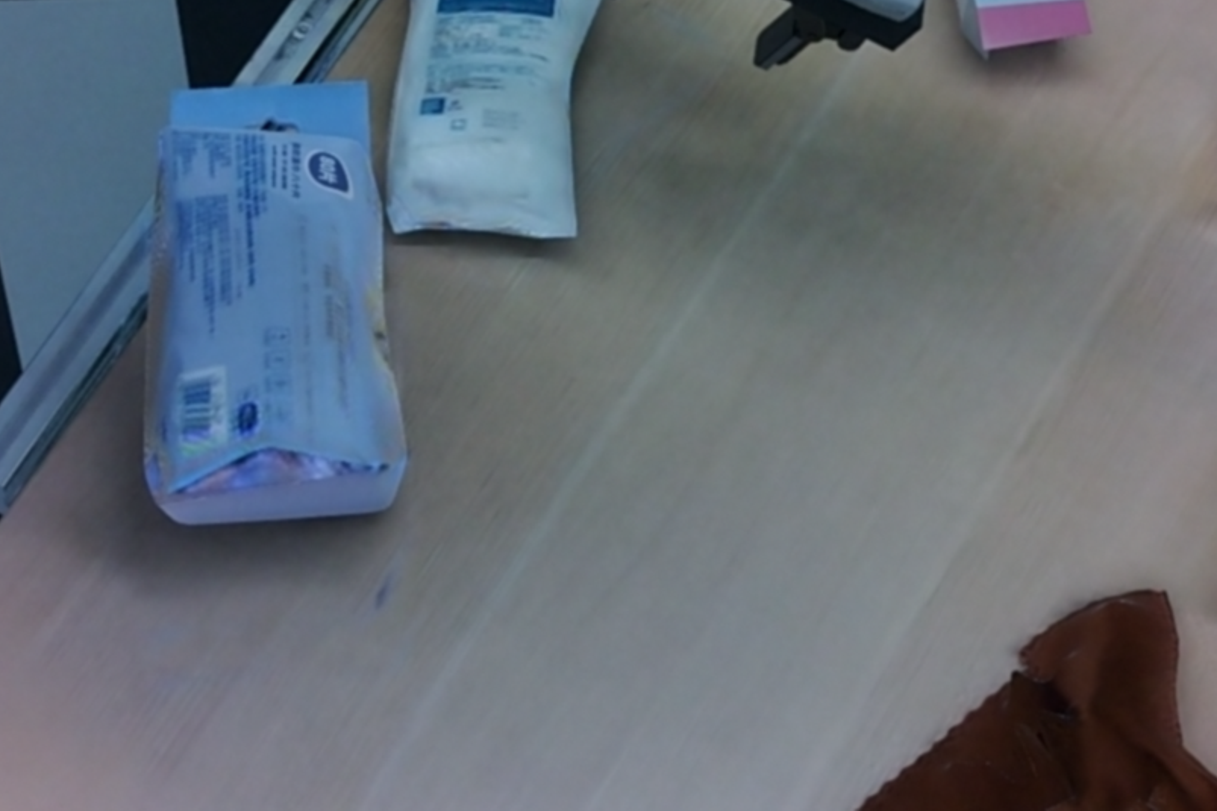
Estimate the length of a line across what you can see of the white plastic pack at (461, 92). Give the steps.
Actual size ≈ 9.2 cm
Opposite edges: (395, 87), (567, 102)
Size in pixels = √((567 − 395)² + (102 − 87)²) = 173 px
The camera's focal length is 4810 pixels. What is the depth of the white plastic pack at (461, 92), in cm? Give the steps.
Distance = focal length × actual size ÷ size in pixels = 4810 × 9.2 ÷ 173 = 255.8 cm
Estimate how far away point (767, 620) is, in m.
2.351
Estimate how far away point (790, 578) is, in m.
2.365
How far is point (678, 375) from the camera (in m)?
2.437
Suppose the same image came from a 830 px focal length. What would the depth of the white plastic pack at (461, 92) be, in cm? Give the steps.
Distance = focal length × actual size ÷ size in pixels = 830 × 9.2 ÷ 173 = 44.1 cm
